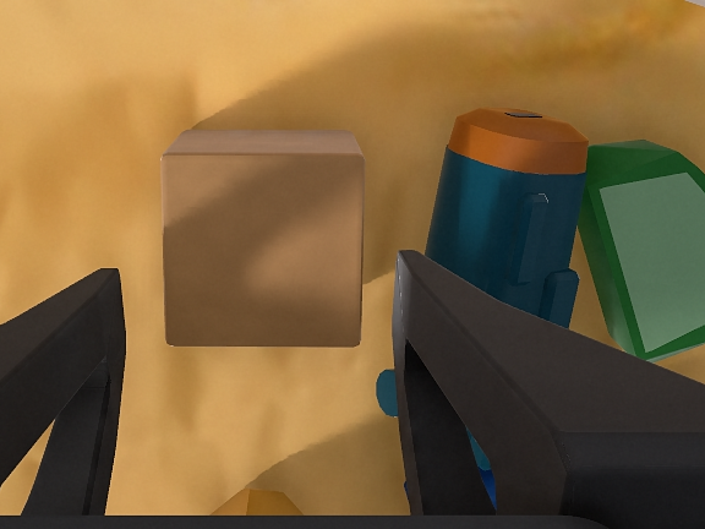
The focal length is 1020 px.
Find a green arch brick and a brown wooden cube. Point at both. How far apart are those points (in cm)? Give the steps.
Green arch brick: at (646, 300), depth: about 16.9 cm
Brown wooden cube: at (230, 195), depth: about 15.0 cm
Difference in the image plane: about 7.0 cm
Depth difference = 16.9 - 15.0 = 1.9 cm
Distance = sqrt(difference in the image plane^2 + depth difference^2) = sqrt(7.0^2 + 1.9^2) = 7.3 cm
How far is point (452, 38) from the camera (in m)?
0.17
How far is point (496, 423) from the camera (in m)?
0.09
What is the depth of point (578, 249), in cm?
18.5
